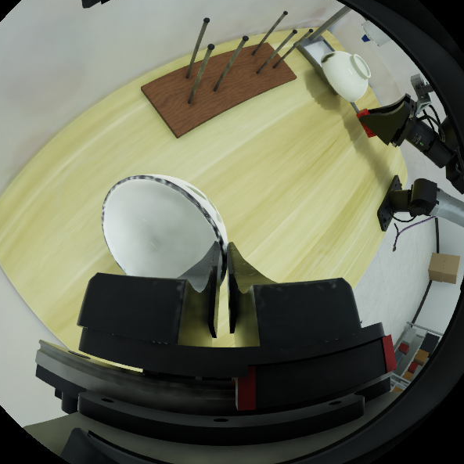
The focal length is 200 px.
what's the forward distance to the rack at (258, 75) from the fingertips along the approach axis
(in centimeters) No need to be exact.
approx. 29 cm
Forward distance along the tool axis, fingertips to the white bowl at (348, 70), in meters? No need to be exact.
approx. 0.27 m
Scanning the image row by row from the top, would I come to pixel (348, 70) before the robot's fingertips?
yes
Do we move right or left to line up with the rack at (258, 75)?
right
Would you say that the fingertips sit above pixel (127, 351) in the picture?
yes
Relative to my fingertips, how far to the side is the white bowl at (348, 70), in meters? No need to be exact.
right: 0.22 m
